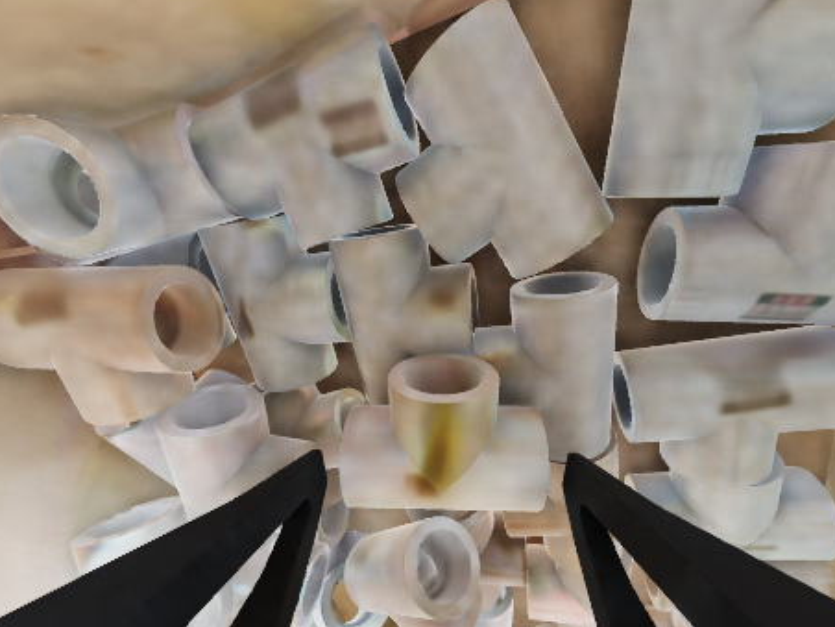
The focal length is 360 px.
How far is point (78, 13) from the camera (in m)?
0.066
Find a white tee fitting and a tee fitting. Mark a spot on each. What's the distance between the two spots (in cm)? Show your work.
White tee fitting: pixel (411, 465), depth ≈ 10.6 cm
Tee fitting: pixel (470, 176), depth ≈ 9.6 cm
Offset in the image plane ≈ 8.1 cm
Depth offset = 10.6 - 9.6 = 1.0 cm
Distance = sqrt(offset in the image plane^2 + depth offset^2) = sqrt(8.1^2 + 1.0^2) = 8.2 cm
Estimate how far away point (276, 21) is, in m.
0.085
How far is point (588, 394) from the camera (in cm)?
11.9
